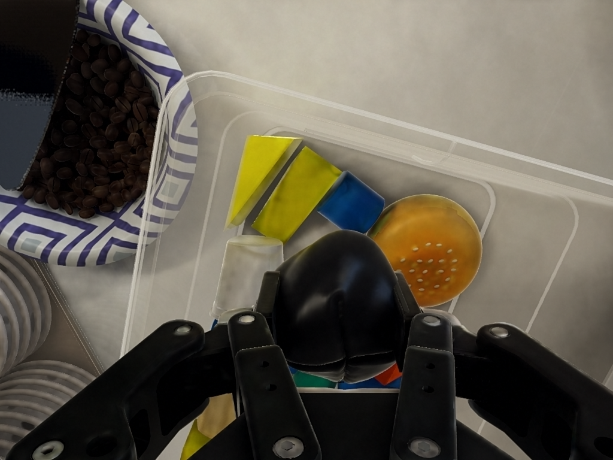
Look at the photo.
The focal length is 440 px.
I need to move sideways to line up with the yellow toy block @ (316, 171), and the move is 0.005 m to the left.
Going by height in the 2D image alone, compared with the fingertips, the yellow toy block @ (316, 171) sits higher.
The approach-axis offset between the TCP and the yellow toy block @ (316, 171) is 0.073 m.
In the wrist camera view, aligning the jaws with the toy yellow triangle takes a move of 0.028 m to the left and 0.045 m up.
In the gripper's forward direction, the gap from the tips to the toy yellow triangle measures 0.075 m.
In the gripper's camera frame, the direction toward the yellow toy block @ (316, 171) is up.
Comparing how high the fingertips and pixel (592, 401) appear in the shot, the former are higher.
